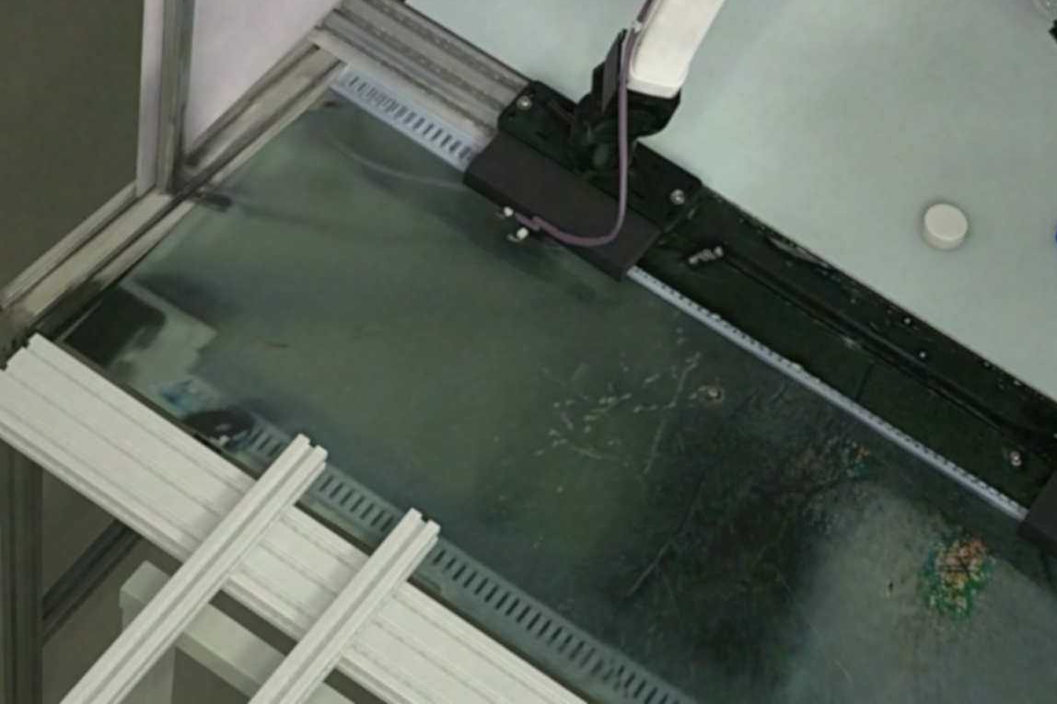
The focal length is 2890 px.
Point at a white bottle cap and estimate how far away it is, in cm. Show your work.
Position in the image: (934, 228)
Endpoints: (924, 216), (963, 236)
Span in pixels = √((963 - 924)² + (236 - 216)²) = 44 px
Real span ≈ 4.2 cm
Distance = focal length · real span / span in pixels = 2890 · 4.2 / 44 = 275.9 cm
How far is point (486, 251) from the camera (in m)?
2.707
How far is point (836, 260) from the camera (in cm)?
276.0
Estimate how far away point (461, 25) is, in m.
2.869
